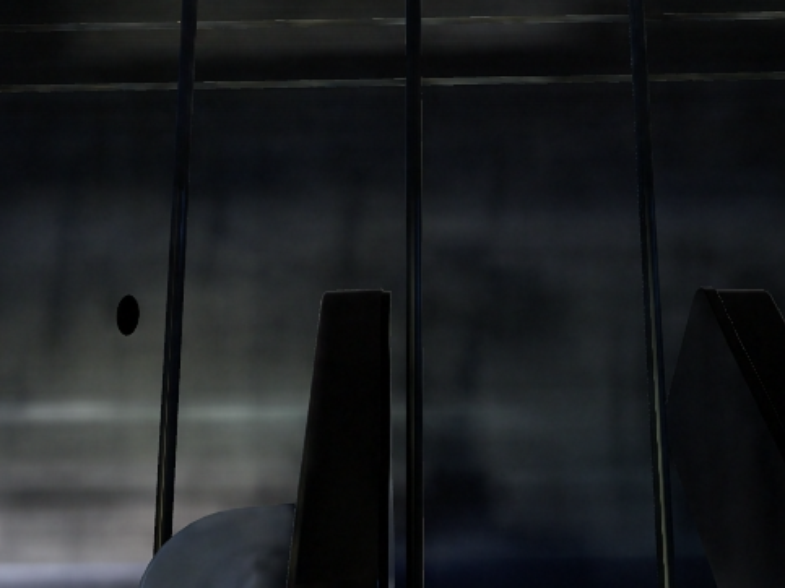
**Question:** The spot at (624, 38) within 8 inches of the fingers' ends?
**Answer:** yes

**Question:** Align with the spot at (21, 444): left or right?
**Answer:** left

**Question:** How far should I advance the hand so its fingertips are level with the spot at (21, 444) in inches?
**Answer:** approx. 1 inch

**Question:** Distance between end-effector fingertips and the spot at (434, 473) in inches?
**Answer:** approx. 2 inches

